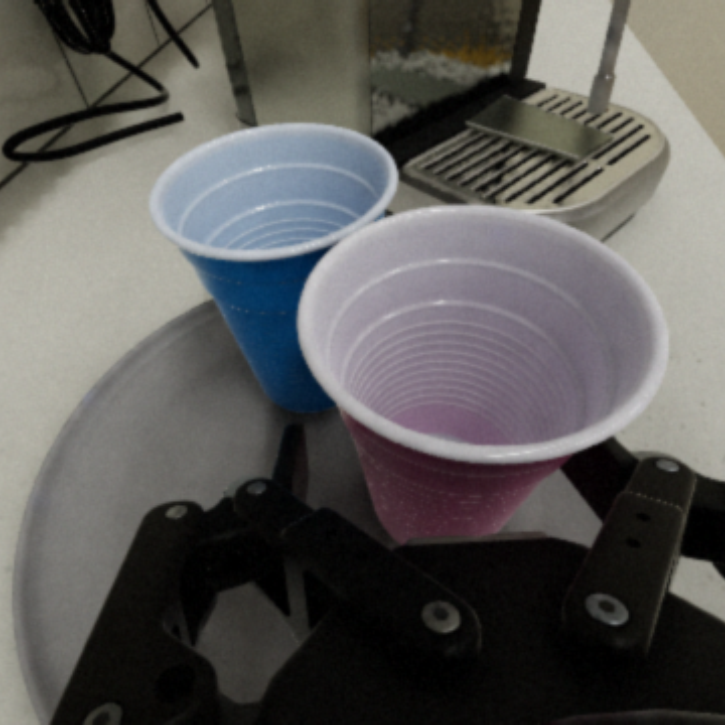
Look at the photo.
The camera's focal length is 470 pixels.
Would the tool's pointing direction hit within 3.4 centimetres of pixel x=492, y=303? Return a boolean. False
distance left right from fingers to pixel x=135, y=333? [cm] Around 16.2 centimetres left.
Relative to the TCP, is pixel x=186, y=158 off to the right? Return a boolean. False
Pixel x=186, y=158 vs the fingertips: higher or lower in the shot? Pixel x=186, y=158 is higher in the shot.
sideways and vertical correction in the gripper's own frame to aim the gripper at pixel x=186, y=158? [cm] The gripper should go 9.3 centimetres left and 9.3 centimetres up.
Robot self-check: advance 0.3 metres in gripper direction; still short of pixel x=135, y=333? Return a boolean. False
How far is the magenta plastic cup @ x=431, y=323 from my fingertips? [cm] The gap is 3.7 centimetres.
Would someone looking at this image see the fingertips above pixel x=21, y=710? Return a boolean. True.
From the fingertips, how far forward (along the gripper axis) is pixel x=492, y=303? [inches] 0.3 inches.
